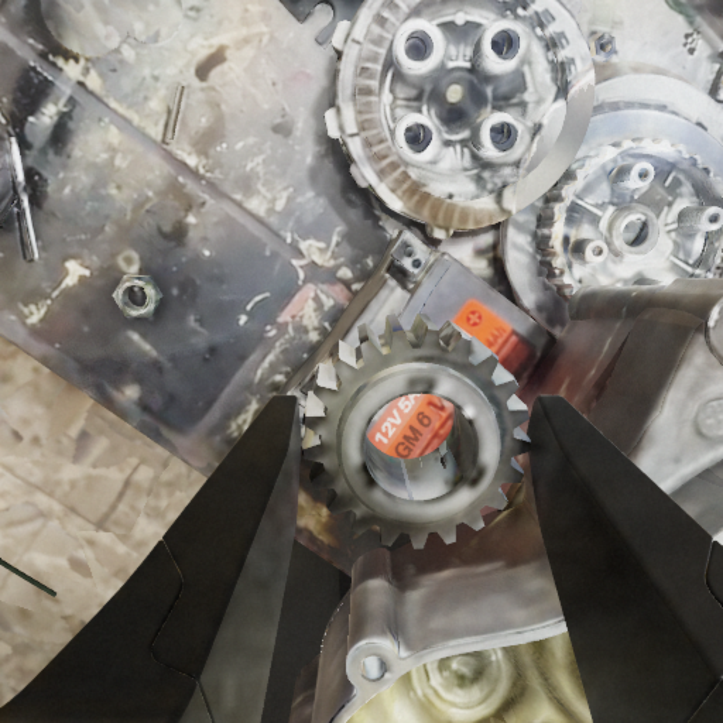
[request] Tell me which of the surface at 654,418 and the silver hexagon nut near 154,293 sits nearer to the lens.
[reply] surface at 654,418
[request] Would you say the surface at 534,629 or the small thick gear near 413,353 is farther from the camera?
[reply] surface at 534,629
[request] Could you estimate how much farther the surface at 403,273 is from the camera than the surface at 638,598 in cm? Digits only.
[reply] 20.3
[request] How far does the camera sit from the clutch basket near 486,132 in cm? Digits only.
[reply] 27.7
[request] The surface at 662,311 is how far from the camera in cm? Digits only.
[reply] 18.0
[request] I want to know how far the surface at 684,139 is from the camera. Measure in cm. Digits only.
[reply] 29.5
